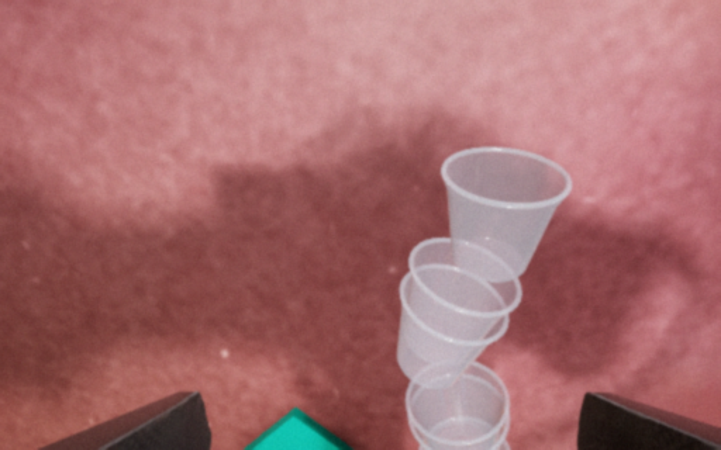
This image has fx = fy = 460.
[request] Determine whether the point at (210, 397) or the clear cup @ (513, 225) is closer to the camera.
[reply] the clear cup @ (513, 225)
[request] Is the point at (473, 58) nearer to the point the photo was taken from than the point at (368, 442)?
[reply] yes
[request] Tell me if the point at (373, 20) is beyond 120 mm from the camera.
[reply] yes
[request] In this picture, how far from the camera is the point at (187, 184)?
[reply] 180 mm
